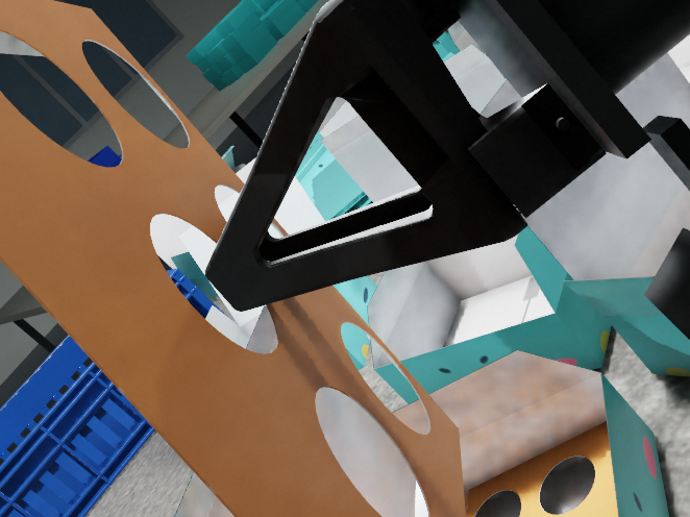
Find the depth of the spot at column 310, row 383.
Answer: approximately 7.9 inches
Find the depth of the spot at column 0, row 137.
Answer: approximately 6.2 inches
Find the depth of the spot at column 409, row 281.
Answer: approximately 31.5 inches
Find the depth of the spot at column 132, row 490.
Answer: approximately 43.5 inches
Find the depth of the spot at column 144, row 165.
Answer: approximately 8.3 inches
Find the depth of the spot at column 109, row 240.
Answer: approximately 6.5 inches
